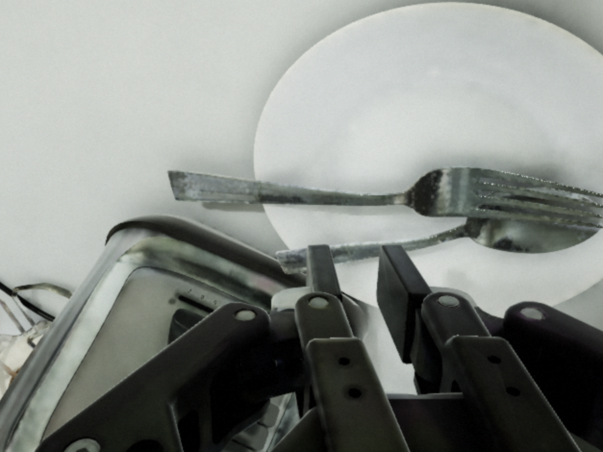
What's the left/right, up/down, in/out move that gets the jaws onto the silver fork at pixel (439, 192) (centimetres)? Number only. Count right and down and forward as positive.
Answer: [+5.0, -0.8, +6.5]
Is the gripper going to be short of point (228, 285) even after moving 5cm in the direction it points?
Answer: yes
Should the TCP slide left or right to align with point (228, 285)?
Answer: left
wrist camera vertical offset from the tool axis to point (228, 285)
(Unit: centimetres) Number only. Use signs: + is down.
Answer: +5.8
